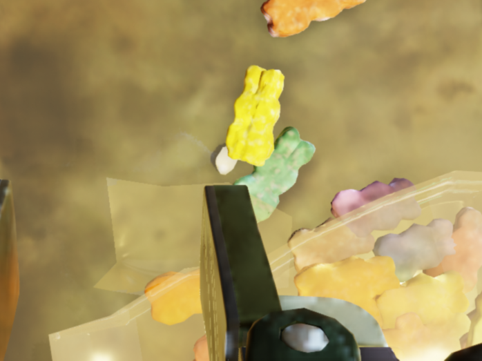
A gripper closing on the yellow gummy bear near 253,108 needs an opening of about 13 mm.
The object referred to as the yellow gummy bear near 253,108 is roughly 26 mm long.
Straight-line distance, the yellow gummy bear near 253,108 to the orange gummy bear near 318,3: 35 mm.
Measured from the camera, the orange gummy bear near 318,3 is 223 mm away.
From the viewpoint of this photo, the green gummy bear near 286,162 is 225 mm away.
